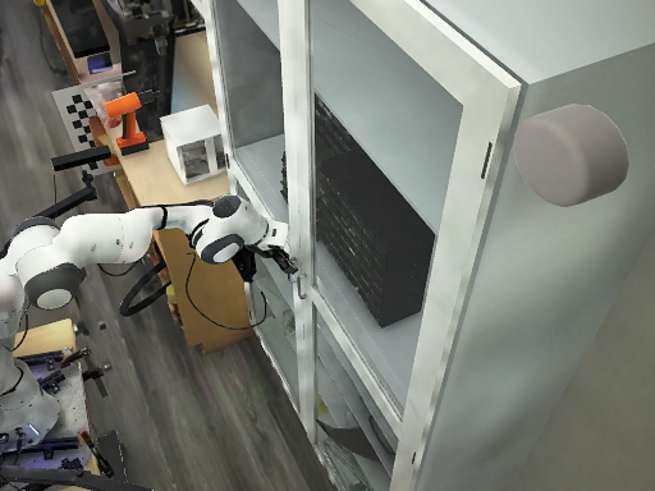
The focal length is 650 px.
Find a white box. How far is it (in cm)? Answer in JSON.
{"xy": [191, 140], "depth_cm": 229.2}
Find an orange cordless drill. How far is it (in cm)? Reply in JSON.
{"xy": [126, 146], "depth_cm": 248.3}
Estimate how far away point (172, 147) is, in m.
2.350
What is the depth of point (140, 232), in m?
1.437
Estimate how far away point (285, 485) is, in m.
2.625
